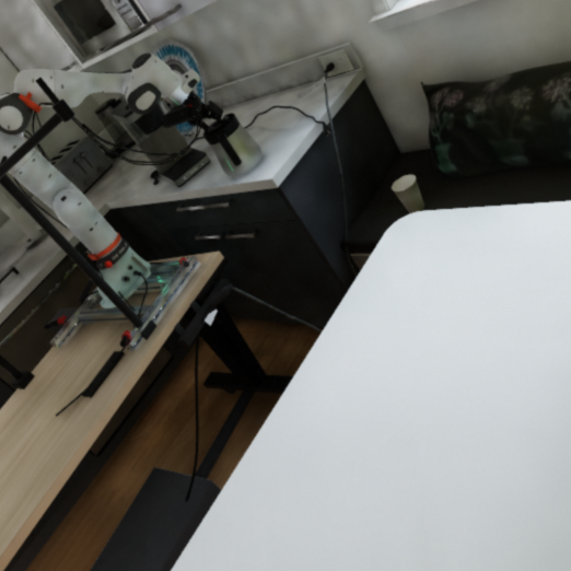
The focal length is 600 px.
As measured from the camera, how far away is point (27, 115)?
1729 millimetres

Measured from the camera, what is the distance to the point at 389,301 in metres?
1.48

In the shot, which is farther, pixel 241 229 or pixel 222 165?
pixel 241 229

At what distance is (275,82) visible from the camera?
2523mm

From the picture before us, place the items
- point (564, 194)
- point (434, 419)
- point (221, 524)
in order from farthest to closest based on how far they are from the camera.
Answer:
point (564, 194), point (221, 524), point (434, 419)

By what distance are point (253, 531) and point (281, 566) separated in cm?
11.1

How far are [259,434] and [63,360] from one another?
3.220 feet

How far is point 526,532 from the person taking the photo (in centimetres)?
92.7

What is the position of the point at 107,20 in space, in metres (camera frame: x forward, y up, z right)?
(2.234, 0.995, -0.668)

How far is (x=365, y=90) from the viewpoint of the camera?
2.30 metres

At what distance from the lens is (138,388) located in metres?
2.91

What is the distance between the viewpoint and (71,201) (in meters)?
1.84

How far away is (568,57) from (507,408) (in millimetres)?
1251

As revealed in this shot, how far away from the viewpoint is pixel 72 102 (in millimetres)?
1806

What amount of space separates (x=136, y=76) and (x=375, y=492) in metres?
1.41

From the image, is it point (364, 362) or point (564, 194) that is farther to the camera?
point (564, 194)

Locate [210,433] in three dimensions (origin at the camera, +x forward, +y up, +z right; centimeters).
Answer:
(264.5, -66.0, -33.4)
